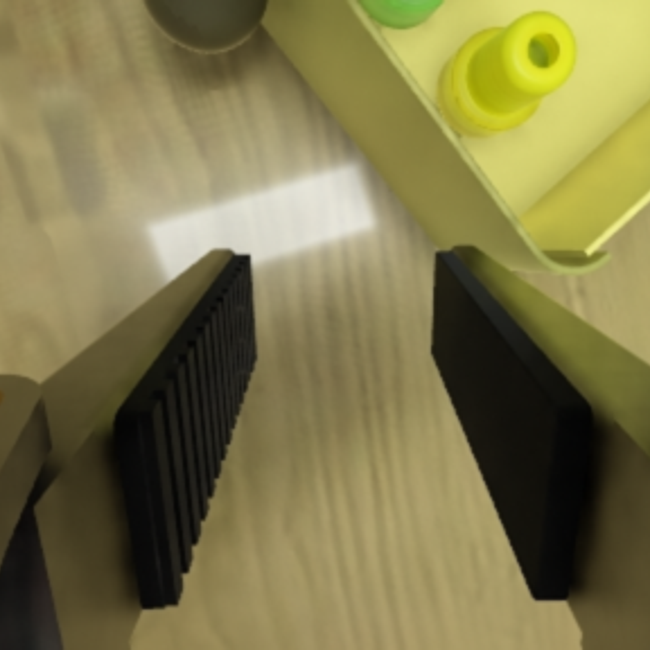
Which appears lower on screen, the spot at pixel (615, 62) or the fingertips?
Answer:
the fingertips
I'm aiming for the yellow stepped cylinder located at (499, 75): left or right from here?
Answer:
right
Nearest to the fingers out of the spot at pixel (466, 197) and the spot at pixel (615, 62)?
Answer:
spot at pixel (466, 197)
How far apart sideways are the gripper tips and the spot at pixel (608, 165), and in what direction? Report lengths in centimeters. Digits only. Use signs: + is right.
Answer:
7.1
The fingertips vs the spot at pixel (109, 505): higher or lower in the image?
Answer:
higher
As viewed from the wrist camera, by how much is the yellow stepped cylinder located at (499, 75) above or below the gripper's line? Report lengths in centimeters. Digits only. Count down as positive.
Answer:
-4.2
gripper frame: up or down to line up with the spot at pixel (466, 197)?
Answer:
up
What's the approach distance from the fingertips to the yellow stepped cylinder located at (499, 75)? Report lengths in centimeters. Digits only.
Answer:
4.5
